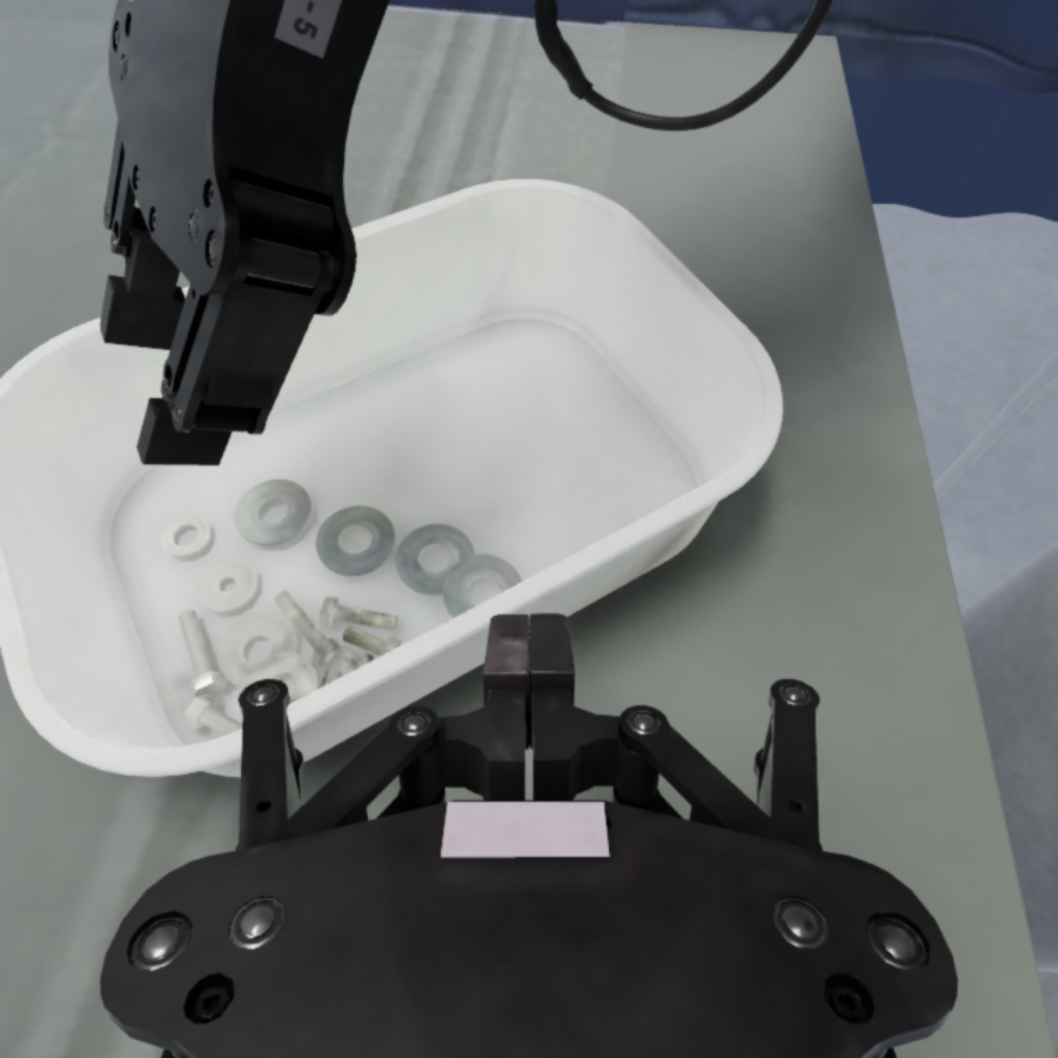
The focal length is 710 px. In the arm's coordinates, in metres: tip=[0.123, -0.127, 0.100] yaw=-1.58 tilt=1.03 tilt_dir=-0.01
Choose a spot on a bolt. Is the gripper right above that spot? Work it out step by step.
Bolt: pixel (203, 706)
Where the gripper would land: (524, 753)
Error right in the image ≈ -0.103 m
Error up in the image ≈ 0.011 m
Image right, in the arm's axes = (cos(yaw), sin(yaw)) = (cos(-1.58), sin(-1.58)) = (-0.009, -1.000)
Image up, in the arm's axes = (-sin(yaw), cos(yaw)) = (1.000, -0.009)
Move = error right × image right + error up × image up = -0.103 × (-0.009, -1.000) + 0.011 × (1.000, -0.009) = (0.012, 0.103) m
Goal = tip + move = (0.123, -0.127) + (0.012, 0.103) = (0.135, -0.024) m
Distance to move = √(0.012² + 0.103²) = 0.104 m
Lined up (within 0.02 m)? 0.104 ≥ 0.02, so no
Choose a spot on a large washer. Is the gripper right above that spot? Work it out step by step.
Large washer: pixel (350, 564)
Where the gripper would land: (524, 753)
Error right in the image ≈ -0.065 m
Error up in the image ≈ 0.065 m
Image right, in the arm's axes = (cos(yaw), sin(yaw)) = (cos(-1.58), sin(-1.58)) = (-0.009, -1.000)
Image up, in the arm's axes = (-sin(yaw), cos(yaw)) = (1.000, -0.009)
Move = error right × image right + error up × image up = -0.065 × (-0.009, -1.000) + 0.065 × (1.000, -0.009) = (0.066, 0.064) m
Goal = tip + move = (0.123, -0.127) + (0.066, 0.064) = (0.189, -0.063) m
Distance to move = √(0.066² + 0.064²) = 0.092 m
Lined up (within 0.02 m)? 0.092 ≥ 0.02, so no
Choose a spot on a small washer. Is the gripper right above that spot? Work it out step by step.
Small washer: pixel (252, 624)
Where the gripper would land: (524, 753)
Error right in the image ≈ -0.095 m
Error up in the image ≈ 0.042 m
Image right, in the arm's axes = (cos(yaw), sin(yaw)) = (cos(-1.58), sin(-1.58)) = (-0.009, -1.000)
Image up, in the arm's axes = (-sin(yaw), cos(yaw)) = (1.000, -0.009)
Move = error right × image right + error up × image up = -0.095 × (-0.009, -1.000) + 0.042 × (1.000, -0.009) = (0.043, 0.095) m
Goal = tip + move = (0.123, -0.127) + (0.043, 0.095) = (0.166, -0.032) m
Distance to move = √(0.043² + 0.095²) = 0.104 m
Lined up (within 0.02 m)? 0.104 ≥ 0.02, so no
